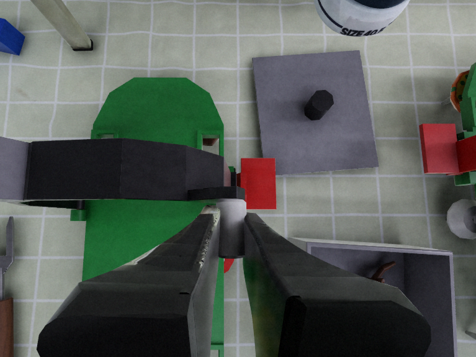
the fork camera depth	20.8 cm
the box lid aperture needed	11.2 cm
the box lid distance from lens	24.3 cm
